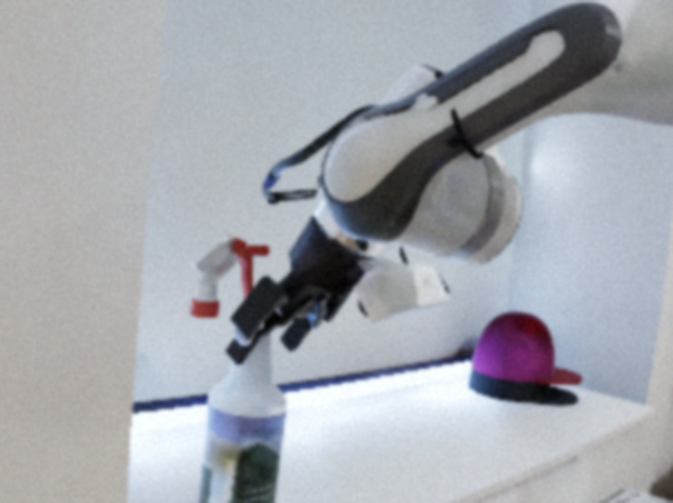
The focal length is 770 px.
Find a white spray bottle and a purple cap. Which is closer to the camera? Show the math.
White spray bottle: at (226, 445), depth: about 77.1 cm
Purple cap: at (506, 340), depth: about 140.7 cm
Depths: 77.1 < 140.7
Answer: white spray bottle
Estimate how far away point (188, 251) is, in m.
1.099
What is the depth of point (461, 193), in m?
0.560
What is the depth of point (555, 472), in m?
1.148
